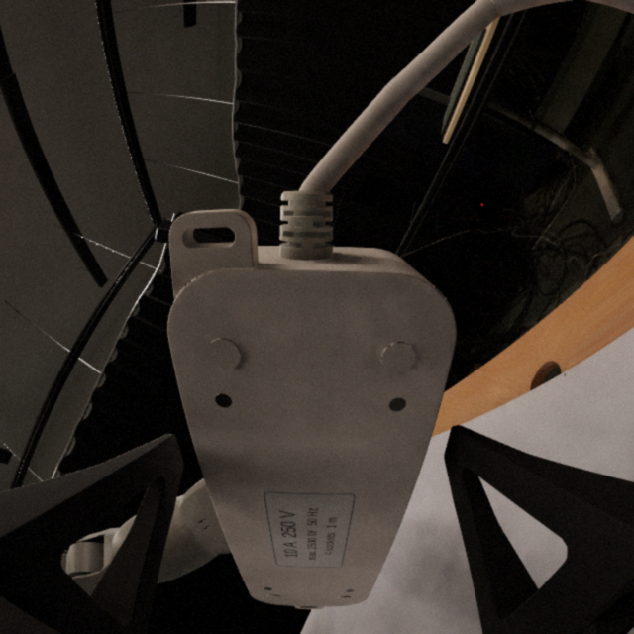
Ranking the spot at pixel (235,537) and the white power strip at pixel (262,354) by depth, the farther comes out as the spot at pixel (235,537).
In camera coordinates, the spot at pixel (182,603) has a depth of 1170 mm.
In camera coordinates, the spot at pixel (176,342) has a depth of 72 mm.
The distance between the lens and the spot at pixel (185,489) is 1512 mm.
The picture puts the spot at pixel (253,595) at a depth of 138 mm.
